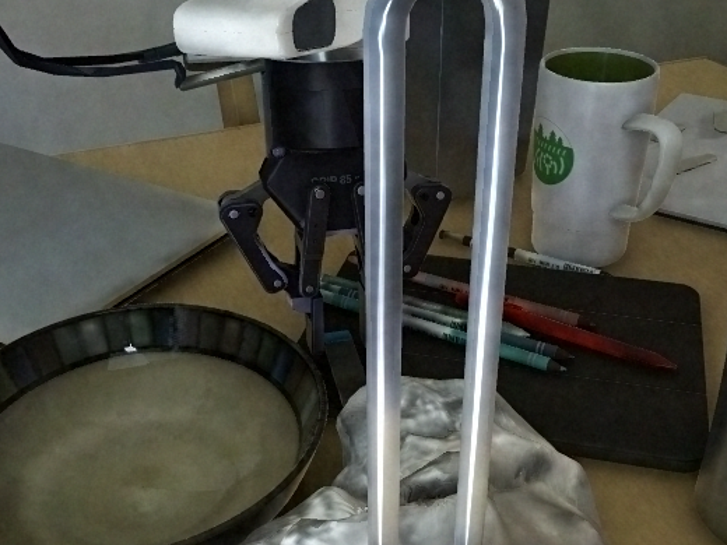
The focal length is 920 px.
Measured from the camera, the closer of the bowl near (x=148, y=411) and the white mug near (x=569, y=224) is the bowl.
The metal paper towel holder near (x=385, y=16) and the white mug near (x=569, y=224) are 0.494 metres apart.
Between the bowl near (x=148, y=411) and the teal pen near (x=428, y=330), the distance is 0.182 metres.
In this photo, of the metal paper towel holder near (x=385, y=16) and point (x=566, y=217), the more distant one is point (x=566, y=217).
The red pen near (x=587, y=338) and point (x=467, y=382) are 0.325 metres apart.
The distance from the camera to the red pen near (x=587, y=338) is 0.578 metres.
